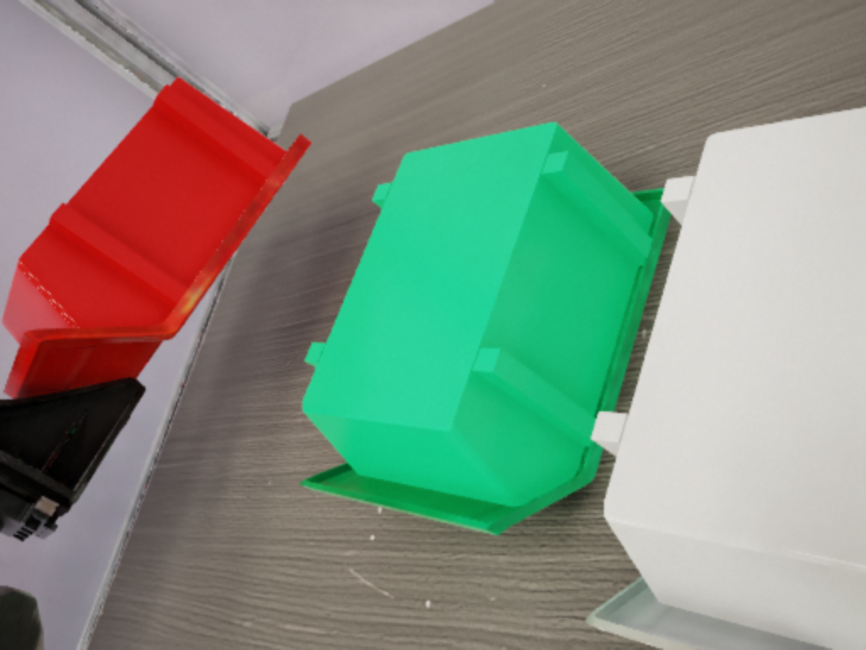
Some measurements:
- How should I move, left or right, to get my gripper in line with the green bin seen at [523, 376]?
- Right.
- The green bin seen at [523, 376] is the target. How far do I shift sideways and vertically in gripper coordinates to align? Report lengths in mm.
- Right: 32 millimetres, down: 81 millimetres.
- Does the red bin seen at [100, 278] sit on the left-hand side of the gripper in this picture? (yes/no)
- Yes.
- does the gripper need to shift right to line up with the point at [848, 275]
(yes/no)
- Yes.
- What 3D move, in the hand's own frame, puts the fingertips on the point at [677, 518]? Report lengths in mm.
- Right: 66 millimetres, down: 81 millimetres, forward: 132 millimetres.
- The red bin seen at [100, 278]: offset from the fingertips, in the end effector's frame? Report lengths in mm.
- Left: 162 millimetres, down: 72 millimetres, forward: 321 millimetres.
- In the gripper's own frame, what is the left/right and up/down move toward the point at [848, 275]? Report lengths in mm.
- Right: 114 millimetres, down: 18 millimetres.
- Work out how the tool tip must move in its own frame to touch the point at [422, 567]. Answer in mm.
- Left: 8 millimetres, down: 195 millimetres, forward: 261 millimetres.
